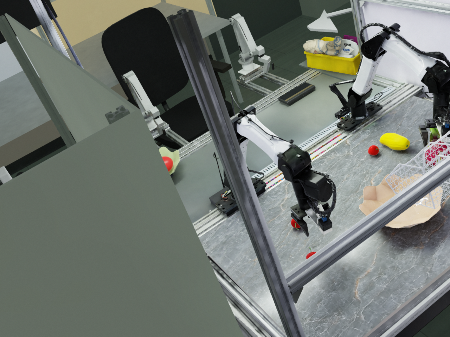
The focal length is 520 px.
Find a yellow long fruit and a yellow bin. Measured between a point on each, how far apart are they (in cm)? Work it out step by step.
Yellow long fruit: pixel (401, 142), depth ≈ 188.4 cm
Yellow bin: pixel (327, 62), depth ≈ 254.6 cm
Gap across the image ≈ 44.3 cm
Depth gap = 254.6 - 188.4 = 66.2 cm
Straight-line distance = √(gap across the image² + depth gap²) = √(44.3² + 66.2²) = 79.7 cm
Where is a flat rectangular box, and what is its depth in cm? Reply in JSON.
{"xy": [300, 93], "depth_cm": 244.7}
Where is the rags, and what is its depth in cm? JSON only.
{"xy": [309, 47], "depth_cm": 256.3}
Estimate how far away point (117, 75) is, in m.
3.15
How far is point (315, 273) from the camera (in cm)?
109.0
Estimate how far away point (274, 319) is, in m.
1.49
